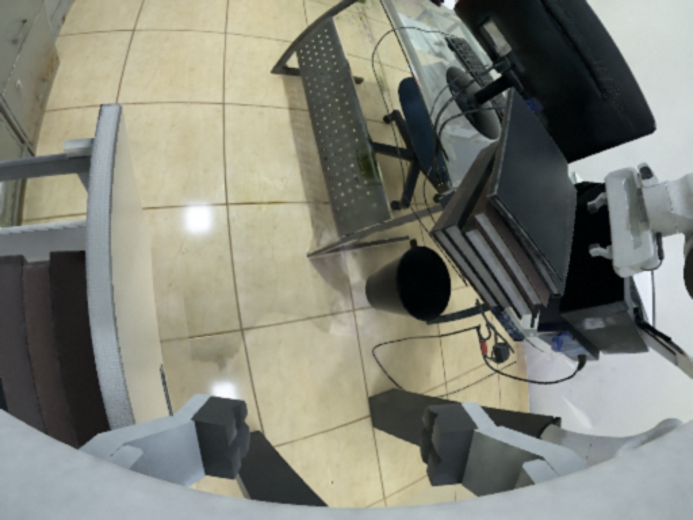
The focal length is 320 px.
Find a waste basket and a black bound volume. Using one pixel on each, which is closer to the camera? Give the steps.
Waste basket: pixel (386, 290), depth ≈ 117.6 cm
Black bound volume: pixel (524, 174), depth ≈ 43.4 cm
Depths: 43.4 < 117.6
Closer to the camera: black bound volume
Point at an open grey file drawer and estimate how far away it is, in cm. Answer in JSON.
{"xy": [111, 207], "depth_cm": 12.3}
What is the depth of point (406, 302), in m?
1.381
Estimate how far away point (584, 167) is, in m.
1.362
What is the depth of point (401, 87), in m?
1.065
